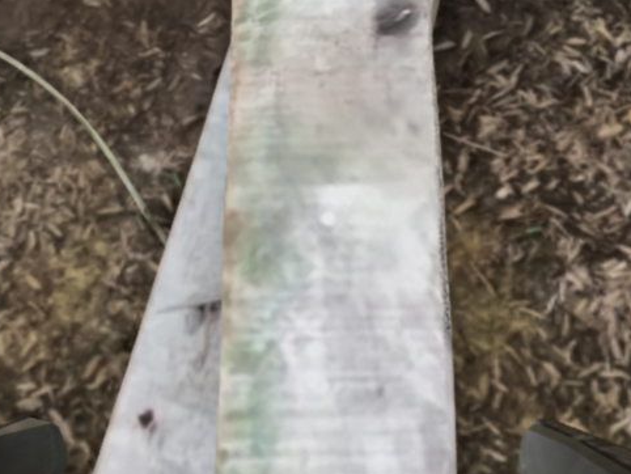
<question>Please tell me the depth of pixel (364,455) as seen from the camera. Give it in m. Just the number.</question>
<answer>0.16</answer>
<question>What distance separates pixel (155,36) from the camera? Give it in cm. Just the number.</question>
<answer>27</answer>
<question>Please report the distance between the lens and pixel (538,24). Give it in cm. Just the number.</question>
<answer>24</answer>
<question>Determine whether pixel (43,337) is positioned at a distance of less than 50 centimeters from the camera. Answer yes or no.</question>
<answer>yes</answer>
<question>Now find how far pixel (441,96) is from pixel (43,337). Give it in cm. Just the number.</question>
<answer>19</answer>
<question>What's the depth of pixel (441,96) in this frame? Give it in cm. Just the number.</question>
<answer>25</answer>
